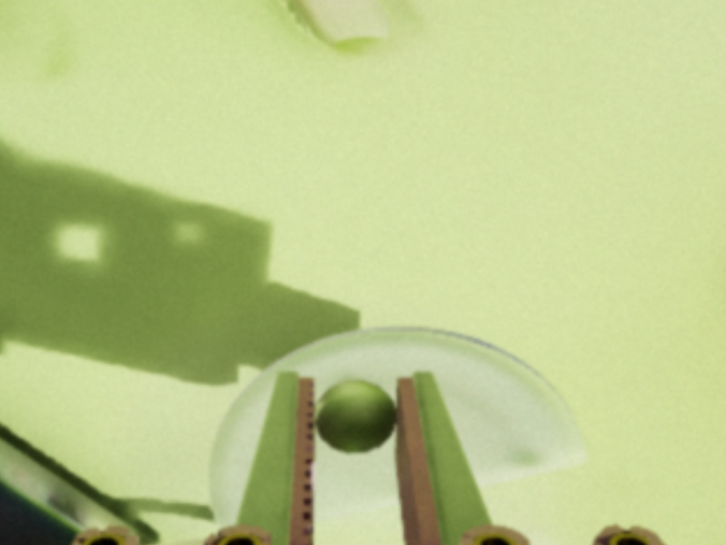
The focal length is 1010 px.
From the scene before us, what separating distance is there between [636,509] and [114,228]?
0.462 ft

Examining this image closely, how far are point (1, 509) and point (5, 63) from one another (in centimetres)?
9.7

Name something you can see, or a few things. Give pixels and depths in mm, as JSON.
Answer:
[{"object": "small green ball", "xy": [365, 427], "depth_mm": 195}]

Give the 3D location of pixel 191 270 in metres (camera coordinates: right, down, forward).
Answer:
(-0.036, 0.000, 0.210)

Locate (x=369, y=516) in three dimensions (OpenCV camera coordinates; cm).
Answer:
(0.2, 5.9, 24.5)

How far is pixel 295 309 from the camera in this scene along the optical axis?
0.706 ft

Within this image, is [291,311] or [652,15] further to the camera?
[291,311]

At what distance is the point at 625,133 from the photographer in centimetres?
19.7

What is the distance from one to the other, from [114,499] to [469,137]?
12.2 cm

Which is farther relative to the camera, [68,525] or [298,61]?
[68,525]

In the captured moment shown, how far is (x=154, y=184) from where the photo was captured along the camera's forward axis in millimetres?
200

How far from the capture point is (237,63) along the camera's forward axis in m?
0.188

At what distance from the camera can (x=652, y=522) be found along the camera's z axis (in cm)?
24.9

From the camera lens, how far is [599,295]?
0.707ft

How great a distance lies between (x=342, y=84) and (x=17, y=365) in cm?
9.6

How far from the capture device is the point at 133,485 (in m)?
0.238

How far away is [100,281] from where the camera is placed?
21.0 centimetres
